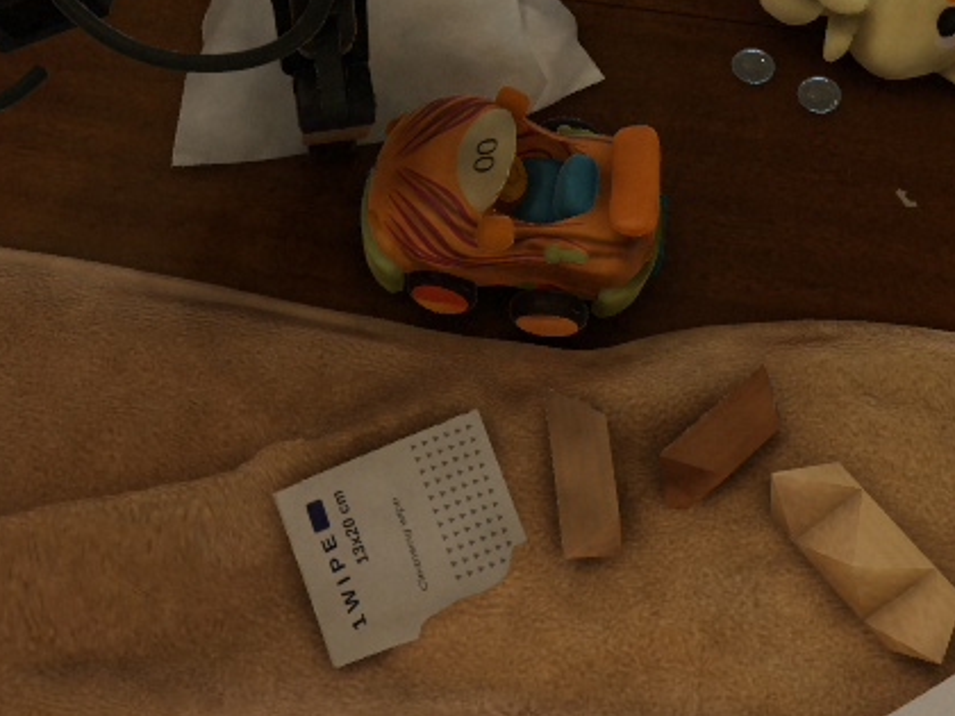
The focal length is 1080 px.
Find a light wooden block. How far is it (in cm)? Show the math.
Pixel: (899, 585)
Edges: (834, 588), (899, 527)
Apparent size = sqrt((899 - 834)^2 + (588 - 527)^2) = 89 px
Real size ≈ 3.2 cm
Distance = focal length * real size / apparent size = 1080 * 3.2 / 89 = 38.8 cm
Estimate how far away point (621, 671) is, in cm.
37.3
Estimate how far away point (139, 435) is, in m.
0.42
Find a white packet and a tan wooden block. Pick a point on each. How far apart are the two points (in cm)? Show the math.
White packet: pixel (444, 533), depth ≈ 38.1 cm
Tan wooden block: pixel (580, 512), depth ≈ 37.9 cm
Offset across the image ≈ 4.8 cm
Depth offset = 38.1 - 37.9 = 0.2 cm
Total distance = sqrt(offset across the image^2 + depth offset^2) = sqrt(4.8^2 + 0.2^2) = 4.8 cm
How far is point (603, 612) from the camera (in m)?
0.38
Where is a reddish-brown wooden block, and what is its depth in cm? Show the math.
Pixel: (690, 462)
Edges: (664, 491), (773, 395)
Apparent size = sqrt((773 - 664)^2 + (491 - 395)^2) = 145 px
Real size ≈ 5.7 cm
Distance = focal length * real size / apparent size = 1080 * 5.7 / 145 = 42.5 cm
